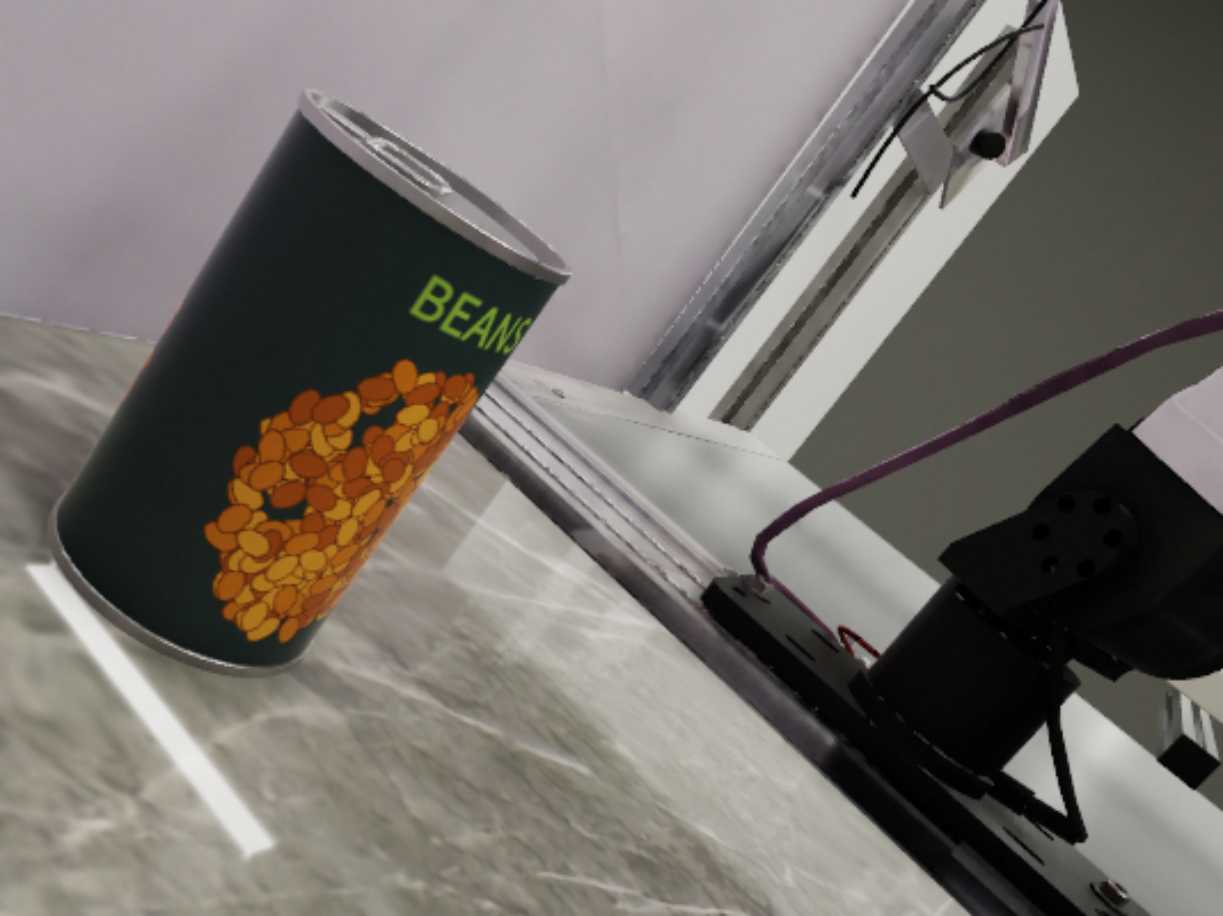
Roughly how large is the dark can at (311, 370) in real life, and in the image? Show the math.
Actual span ~ 11.9 cm
Opposite edges: (133, 638), (447, 167)
Apparent span = sqrt((447 - 133)**2 + (638 - 167)**2) = 566 px
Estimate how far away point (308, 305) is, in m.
0.22
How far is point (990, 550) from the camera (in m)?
0.45
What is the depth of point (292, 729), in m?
0.25
